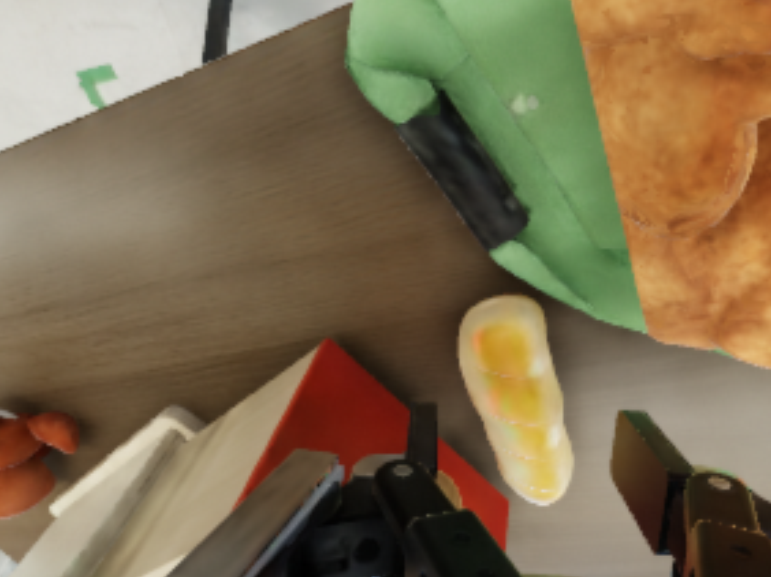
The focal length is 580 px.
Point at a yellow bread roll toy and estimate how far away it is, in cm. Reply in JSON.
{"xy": [515, 324], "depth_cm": 19.6}
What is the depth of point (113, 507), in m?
0.24
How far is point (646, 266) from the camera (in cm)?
14.4
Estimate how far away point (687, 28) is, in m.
0.10
